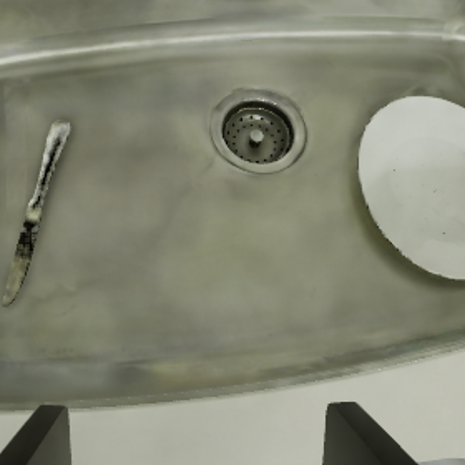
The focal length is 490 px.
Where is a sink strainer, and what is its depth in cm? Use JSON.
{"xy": [236, 138], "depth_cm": 58.8}
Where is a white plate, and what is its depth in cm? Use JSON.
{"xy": [454, 225], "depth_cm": 50.0}
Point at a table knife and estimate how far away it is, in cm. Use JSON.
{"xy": [44, 180], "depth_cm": 51.5}
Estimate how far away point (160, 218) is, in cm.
50.8
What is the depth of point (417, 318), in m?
0.465
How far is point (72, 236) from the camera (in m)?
0.498
